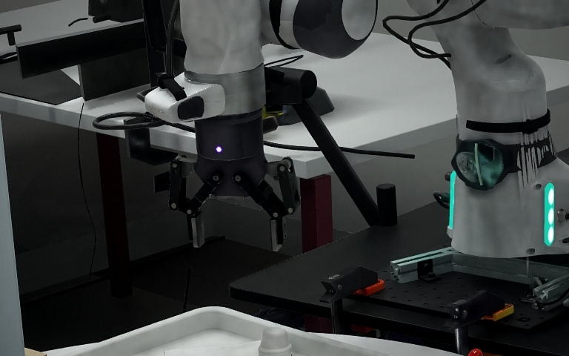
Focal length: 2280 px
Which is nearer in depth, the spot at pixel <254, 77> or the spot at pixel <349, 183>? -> The spot at pixel <254, 77>, by the look of it.
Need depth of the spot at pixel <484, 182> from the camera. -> Around 2.81m.
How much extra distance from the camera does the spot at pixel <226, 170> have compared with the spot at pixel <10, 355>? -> 1.96m.
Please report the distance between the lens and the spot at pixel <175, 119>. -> Close to 2.45m.
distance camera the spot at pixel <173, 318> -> Looks like 2.79m.
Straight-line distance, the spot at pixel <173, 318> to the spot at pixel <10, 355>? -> I'd say 2.22m.
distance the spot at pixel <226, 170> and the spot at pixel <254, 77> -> About 0.12m, straight-line.
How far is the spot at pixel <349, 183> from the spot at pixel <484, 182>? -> roughly 0.41m
